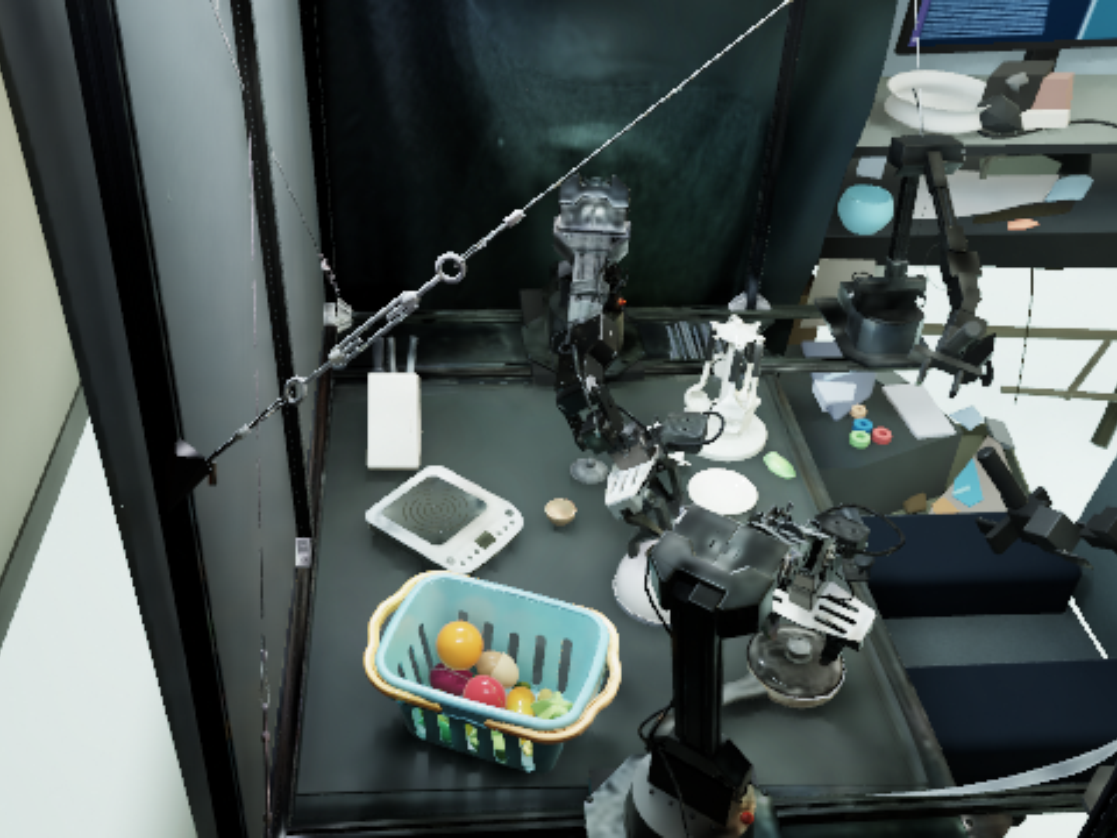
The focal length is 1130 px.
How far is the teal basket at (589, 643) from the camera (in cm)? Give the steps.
Actual span ≈ 27.7 cm
Edge pixels: (368, 635), (607, 704)
Apparent span = √((607 - 368)² + (704 - 635)²) = 249 px
Distance = focal length · actual span / apparent span = 1130 · 27.7 / 249 = 125.7 cm
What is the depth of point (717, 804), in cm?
109.6
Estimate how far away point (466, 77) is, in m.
1.840
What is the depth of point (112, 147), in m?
0.590
